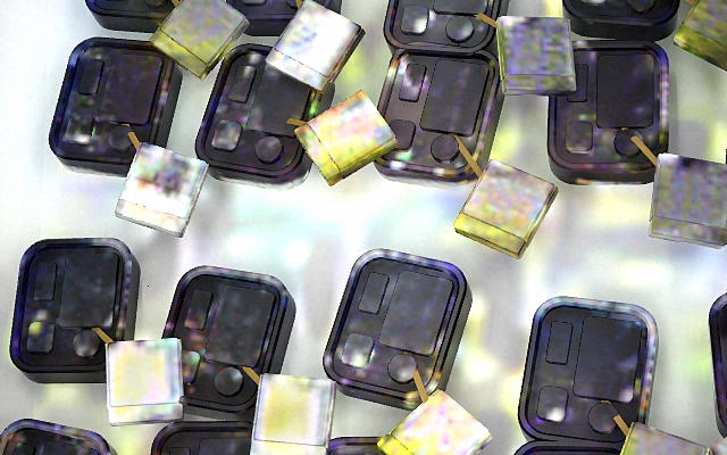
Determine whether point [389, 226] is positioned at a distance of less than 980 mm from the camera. yes
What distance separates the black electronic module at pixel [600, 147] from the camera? 644 mm
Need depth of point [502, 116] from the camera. 665 mm
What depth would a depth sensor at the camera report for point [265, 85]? 677 mm
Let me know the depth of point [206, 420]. 645 mm
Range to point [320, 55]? 672 mm
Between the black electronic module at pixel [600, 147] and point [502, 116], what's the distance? 39 mm
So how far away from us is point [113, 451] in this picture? 638 mm
